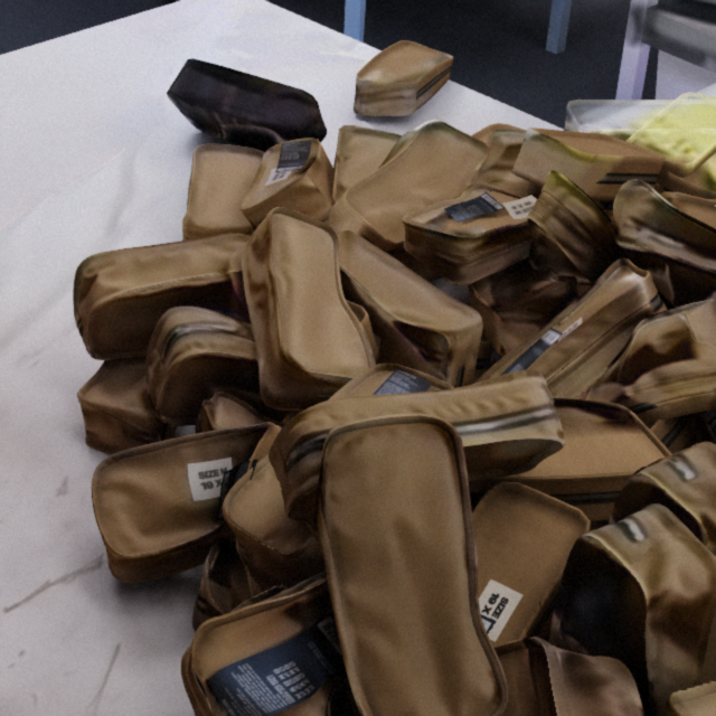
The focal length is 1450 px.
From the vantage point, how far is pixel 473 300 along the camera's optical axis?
1.36 metres

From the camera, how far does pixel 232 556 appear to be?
1078 millimetres

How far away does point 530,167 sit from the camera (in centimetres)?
140.1

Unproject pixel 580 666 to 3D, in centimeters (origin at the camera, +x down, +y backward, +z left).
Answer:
(18.4, -86.7, -13.3)

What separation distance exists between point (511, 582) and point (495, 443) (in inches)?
3.60

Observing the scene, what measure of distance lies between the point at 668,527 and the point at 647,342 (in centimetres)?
26.8

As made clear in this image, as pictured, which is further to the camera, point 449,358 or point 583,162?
point 583,162

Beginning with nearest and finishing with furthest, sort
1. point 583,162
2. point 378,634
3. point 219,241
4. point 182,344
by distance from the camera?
point 378,634
point 182,344
point 219,241
point 583,162

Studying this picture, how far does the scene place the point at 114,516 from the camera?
42.86 inches

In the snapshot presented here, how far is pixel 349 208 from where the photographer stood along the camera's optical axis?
4.618ft

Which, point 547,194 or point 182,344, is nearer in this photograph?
point 182,344

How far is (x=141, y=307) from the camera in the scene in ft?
4.02

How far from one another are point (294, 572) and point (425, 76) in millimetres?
963

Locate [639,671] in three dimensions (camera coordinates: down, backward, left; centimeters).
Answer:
(18.8, -86.7, -16.8)

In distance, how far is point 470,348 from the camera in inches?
48.88

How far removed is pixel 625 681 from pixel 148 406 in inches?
20.09

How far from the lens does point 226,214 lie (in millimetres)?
1502
